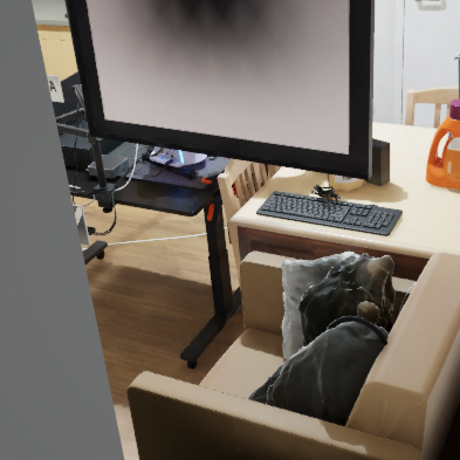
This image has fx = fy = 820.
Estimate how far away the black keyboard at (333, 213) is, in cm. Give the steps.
Real span ≈ 44.5 cm
Edge pixels: (263, 203), (396, 223)
Span in pixels = √((396 - 263)² + (223 - 203)²) = 134 px
Distance from the camera = focal length · real span / span in pixels = 820 · 44.5 / 134 = 272.3 cm
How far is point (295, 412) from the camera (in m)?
2.016
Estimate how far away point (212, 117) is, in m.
1.639
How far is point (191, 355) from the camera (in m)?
3.237
